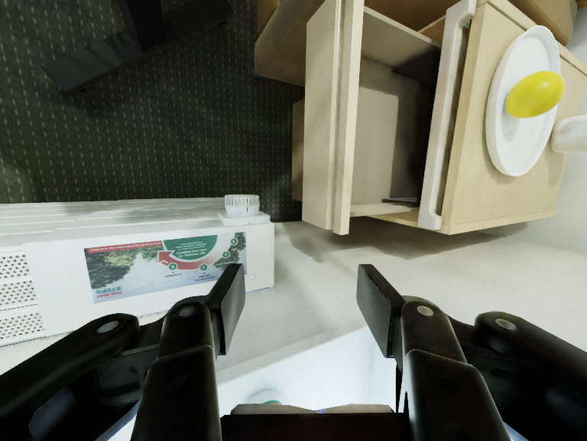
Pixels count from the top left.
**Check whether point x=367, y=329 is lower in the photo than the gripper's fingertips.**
Yes.

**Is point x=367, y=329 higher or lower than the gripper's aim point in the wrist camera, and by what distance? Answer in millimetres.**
Should be 146 mm down.

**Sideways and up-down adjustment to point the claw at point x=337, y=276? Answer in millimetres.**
Roughly 88 mm to the right and 151 mm down.

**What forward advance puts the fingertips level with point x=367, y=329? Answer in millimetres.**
146 mm forward.

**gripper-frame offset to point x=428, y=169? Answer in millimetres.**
The hand-frame displacement from the fingertips to point x=428, y=169 is 258 mm to the right, 66 mm up and 325 mm forward.

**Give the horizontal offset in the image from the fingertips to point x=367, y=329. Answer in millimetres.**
Should be 94 mm to the right.

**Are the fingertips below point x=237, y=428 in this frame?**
No.

